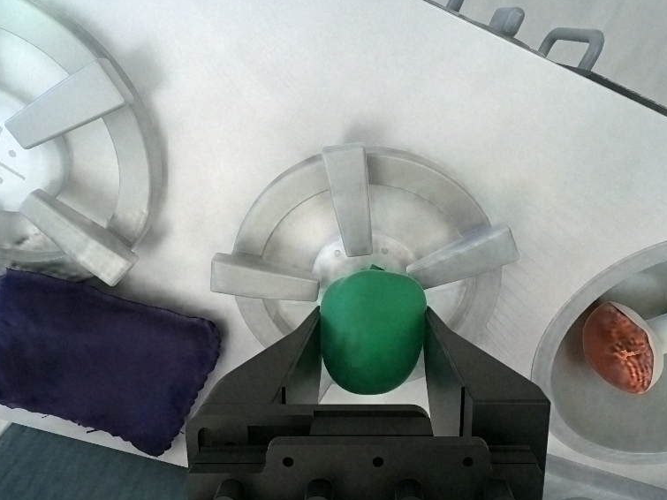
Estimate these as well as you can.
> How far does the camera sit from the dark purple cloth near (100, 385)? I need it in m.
Depth: 0.26 m.
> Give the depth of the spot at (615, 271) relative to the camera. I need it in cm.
The camera is 22 cm from the spot at (615, 271).
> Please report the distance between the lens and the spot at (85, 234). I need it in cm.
I'd say 21 cm.
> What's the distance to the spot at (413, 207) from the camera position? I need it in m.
Estimated at 0.21 m.
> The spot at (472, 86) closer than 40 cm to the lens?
yes
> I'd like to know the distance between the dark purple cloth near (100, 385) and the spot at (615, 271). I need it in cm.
That's roughly 28 cm.
